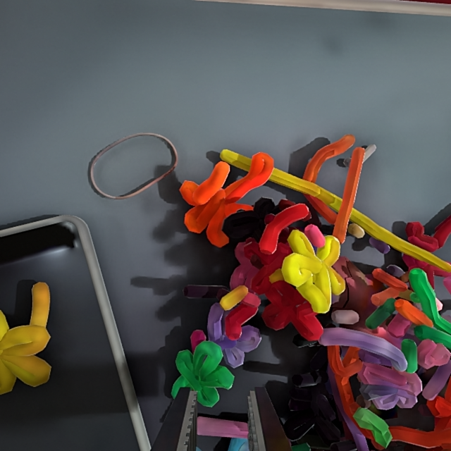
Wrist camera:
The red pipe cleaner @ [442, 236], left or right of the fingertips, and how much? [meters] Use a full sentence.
The horizontal offset in the image from the tool tip to the red pipe cleaner @ [442, 236] is 0.14 m to the right.
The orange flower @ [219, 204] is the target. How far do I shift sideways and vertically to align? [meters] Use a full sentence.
For the TCP to aim directly at the orange flower @ [219, 204], the required in-plane correction is 0.00 m to the left and 0.09 m up.
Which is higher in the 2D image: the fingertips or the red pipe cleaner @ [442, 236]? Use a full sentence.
In the 2D image, the red pipe cleaner @ [442, 236] appears higher than the fingertips.
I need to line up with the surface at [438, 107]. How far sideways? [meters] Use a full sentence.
The lateral move that lines the hand up with the surface at [438, 107] is 0.14 m to the right.
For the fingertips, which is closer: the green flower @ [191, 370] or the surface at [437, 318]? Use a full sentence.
Of the green flower @ [191, 370] and the surface at [437, 318], the fingers are closer to the green flower @ [191, 370].
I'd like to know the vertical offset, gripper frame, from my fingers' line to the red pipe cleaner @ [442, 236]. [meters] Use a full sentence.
Viewed through the wrist-mounted camera, the red pipe cleaner @ [442, 236] is displaced vertically from the gripper's boresight by 0.08 m up.
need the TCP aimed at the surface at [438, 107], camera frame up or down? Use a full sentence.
To face the surface at [438, 107] head-on, the arm should shift in its camera frame up.
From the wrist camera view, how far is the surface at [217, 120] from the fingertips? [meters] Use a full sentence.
Distance from the claw tips to the surface at [217, 120] is estimated at 0.15 m.
